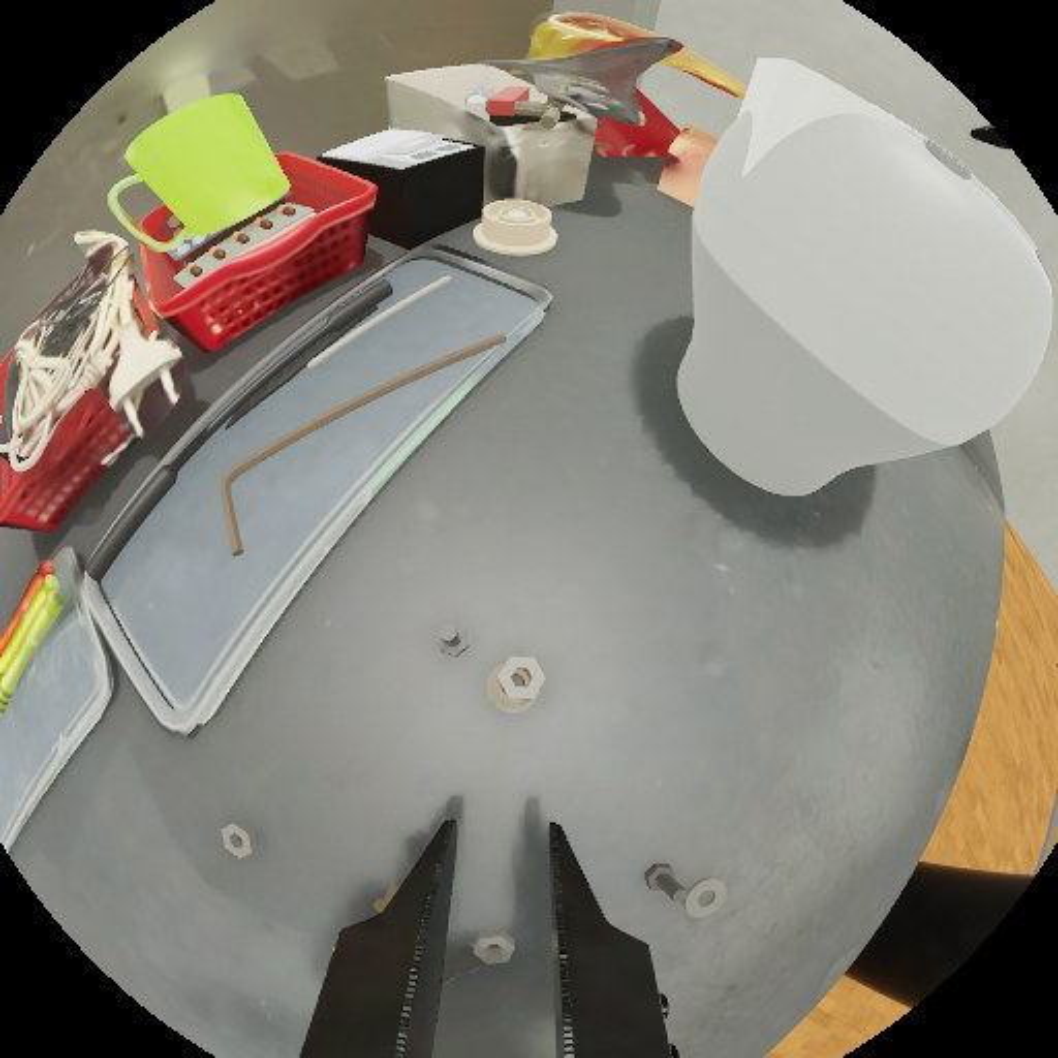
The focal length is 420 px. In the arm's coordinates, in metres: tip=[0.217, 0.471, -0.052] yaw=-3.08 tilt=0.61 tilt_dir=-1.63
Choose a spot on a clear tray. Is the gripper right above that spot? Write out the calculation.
Clear tray: at (300, 488)
Going straight down, the gripper lands at: (499, 789)
Gap right in the image: about -0.075 m
Gap up in the image: about 0.097 m
Image right, in the arm's axes = (cos(yaw), sin(yaw)) = (cos(-3.08), sin(-3.08)) = (-0.998, -0.062)
Image up, in the arm's axes = (-sin(yaw), cos(yaw)) = (0.062, -0.998)
Move = gap right * image right + gap up * image up = -0.075 * (-0.998, -0.062) + 0.097 * (0.062, -0.998) = (0.081, -0.092) m
Goal = tip + move = (0.217, 0.471) + (0.081, -0.092) = (0.298, 0.379) m
Distance to move = sqrt(0.081^2 + (-0.092)^2) = 0.123 m
Lined up (within 0.02 m)? 0.123 >= 0.02, so no
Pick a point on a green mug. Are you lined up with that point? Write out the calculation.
Green mug: at (205, 178)
Going straight down, the gripper lands at: (499, 789)
Gap right in the image: about -0.184 m
Gap up in the image: about 0.265 m
Image right, in the arm's axes = (cos(yaw), sin(yaw)) = (cos(-3.08), sin(-3.08)) = (-0.998, -0.062)
Image up, in the arm's axes = (-sin(yaw), cos(yaw)) = (0.062, -0.998)
Move = gap right * image right + gap up * image up = -0.184 * (-0.998, -0.062) + 0.265 * (0.062, -0.998) = (0.200, -0.253) m
Goal = tip + move = (0.217, 0.471) + (0.200, -0.253) = (0.417, 0.218) m
Distance to move = sqrt(0.200^2 + (-0.253)^2) = 0.323 m
Lined up (within 0.02 m)? 0.323 >= 0.02, so no
